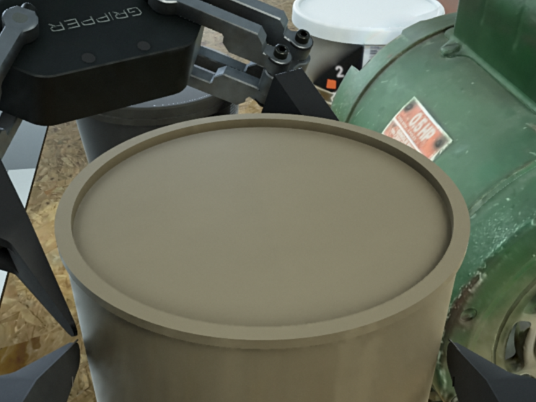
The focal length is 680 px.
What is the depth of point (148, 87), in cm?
24.5
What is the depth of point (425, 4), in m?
0.586
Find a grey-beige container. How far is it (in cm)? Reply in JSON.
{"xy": [280, 326], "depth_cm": 14.0}
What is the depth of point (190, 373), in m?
0.147
